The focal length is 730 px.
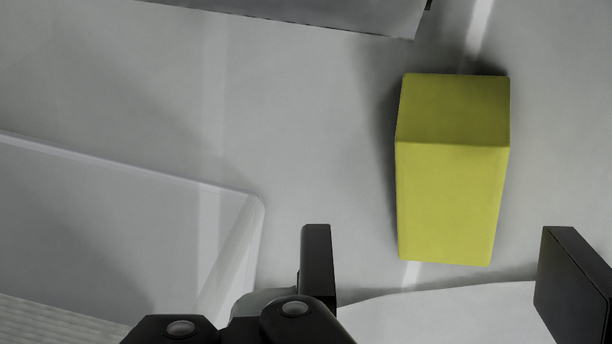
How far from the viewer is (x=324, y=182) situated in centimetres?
23.0

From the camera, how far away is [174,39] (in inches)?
8.49

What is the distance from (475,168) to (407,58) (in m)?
0.037

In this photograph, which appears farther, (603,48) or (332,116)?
(332,116)

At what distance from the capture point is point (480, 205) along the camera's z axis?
206 mm

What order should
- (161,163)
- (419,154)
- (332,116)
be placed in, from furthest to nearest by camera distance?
(161,163) → (332,116) → (419,154)

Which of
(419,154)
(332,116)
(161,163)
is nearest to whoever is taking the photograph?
(419,154)

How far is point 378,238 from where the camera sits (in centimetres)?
23.7

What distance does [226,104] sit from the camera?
223mm

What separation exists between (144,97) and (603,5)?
0.134 metres

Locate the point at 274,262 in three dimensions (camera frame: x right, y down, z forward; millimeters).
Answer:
(-11, 31, 251)

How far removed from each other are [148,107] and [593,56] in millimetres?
131

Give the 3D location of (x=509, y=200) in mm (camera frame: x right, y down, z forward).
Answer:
(62, 9, 220)

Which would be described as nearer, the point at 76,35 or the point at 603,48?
the point at 603,48

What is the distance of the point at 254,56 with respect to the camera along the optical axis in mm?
213

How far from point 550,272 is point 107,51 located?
0.141 meters

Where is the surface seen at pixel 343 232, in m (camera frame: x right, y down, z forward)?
(0.012, 0.020, 0.239)

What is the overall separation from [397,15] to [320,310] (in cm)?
6.5

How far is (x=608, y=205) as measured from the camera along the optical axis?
0.215 meters

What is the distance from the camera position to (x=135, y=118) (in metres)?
0.232

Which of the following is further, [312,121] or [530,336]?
[530,336]

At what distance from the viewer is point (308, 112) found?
0.219 metres

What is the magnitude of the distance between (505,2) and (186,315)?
0.121 m
